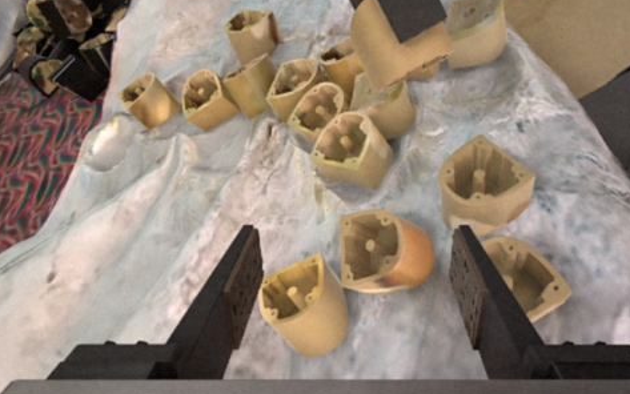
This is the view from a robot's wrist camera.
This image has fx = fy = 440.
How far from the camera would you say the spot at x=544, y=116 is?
31.0 cm.
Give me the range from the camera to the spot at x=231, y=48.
53.3 cm.
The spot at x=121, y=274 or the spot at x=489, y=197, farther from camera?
The spot at x=121, y=274.
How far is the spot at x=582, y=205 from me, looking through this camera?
25.5 cm.
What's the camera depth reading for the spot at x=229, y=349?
14.8 cm.
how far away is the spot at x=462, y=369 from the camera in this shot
23.8 cm.
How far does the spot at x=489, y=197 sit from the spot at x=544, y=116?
11.1 cm.
